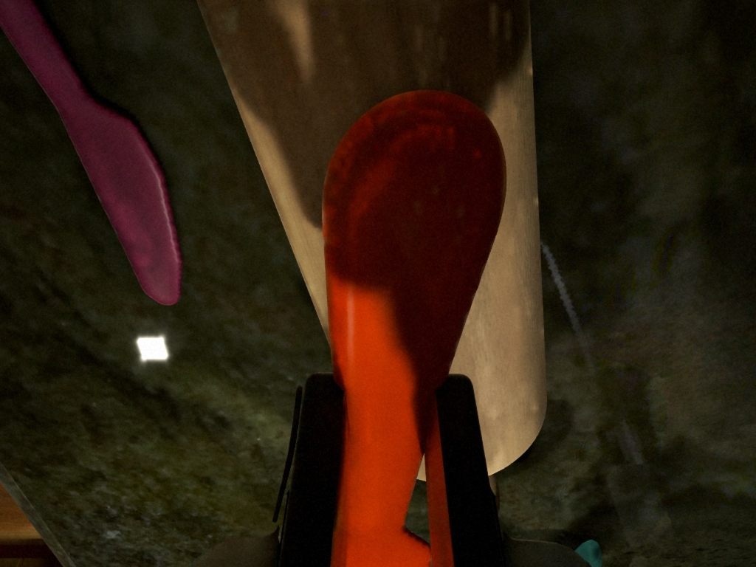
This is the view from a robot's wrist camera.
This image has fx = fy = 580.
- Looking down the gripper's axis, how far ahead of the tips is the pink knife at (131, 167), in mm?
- approx. 92 millimeters
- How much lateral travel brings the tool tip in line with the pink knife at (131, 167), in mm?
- 75 millimeters to the left
